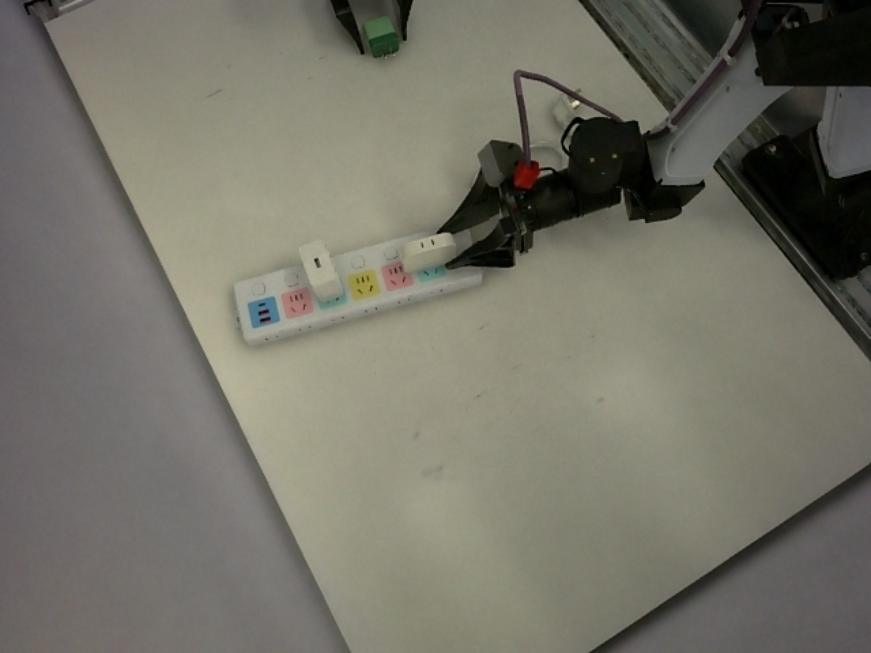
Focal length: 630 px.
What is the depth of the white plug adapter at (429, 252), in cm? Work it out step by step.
Physical span ≈ 6.5 cm
Edge pixels: (401, 260), (455, 245)
Span in the image = √((455 − 401)² + (260 − 245)²) = 56 px
Depth = focal length × physical span / span in the image = 630 × 6.5 / 56 = 73.1 cm
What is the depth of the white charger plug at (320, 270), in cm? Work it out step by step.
Physical span ≈ 7.7 cm
Edge pixels: (310, 242), (331, 300)
Span in the image = √((331 − 310)² + (300 − 242)²) = 62 px
Depth = focal length × physical span / span in the image = 630 × 7.7 / 62 = 78.2 cm
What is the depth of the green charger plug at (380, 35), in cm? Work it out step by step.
Physical span ≈ 5.1 cm
Edge pixels: (375, 19), (387, 55)
Span in the image = √((387 − 375)² + (55 − 19)²) = 38 px
Depth = focal length × physical span / span in the image = 630 × 5.1 / 38 = 84.6 cm
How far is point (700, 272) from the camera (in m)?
0.809
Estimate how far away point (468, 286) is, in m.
0.802
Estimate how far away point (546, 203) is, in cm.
68.8
